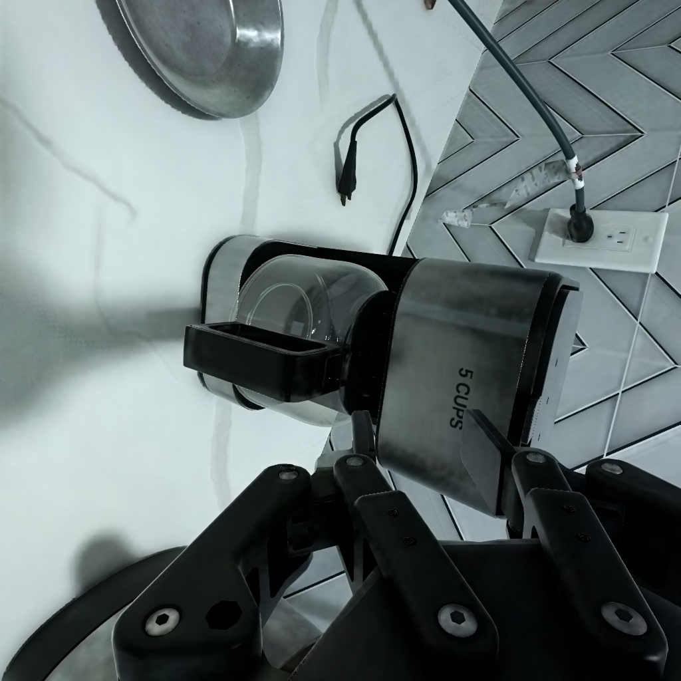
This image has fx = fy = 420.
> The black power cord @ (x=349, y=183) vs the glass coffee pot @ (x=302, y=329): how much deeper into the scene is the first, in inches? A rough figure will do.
approx. 7in
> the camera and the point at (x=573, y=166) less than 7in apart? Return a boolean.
false
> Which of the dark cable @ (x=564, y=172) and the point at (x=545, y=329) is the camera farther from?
the dark cable @ (x=564, y=172)
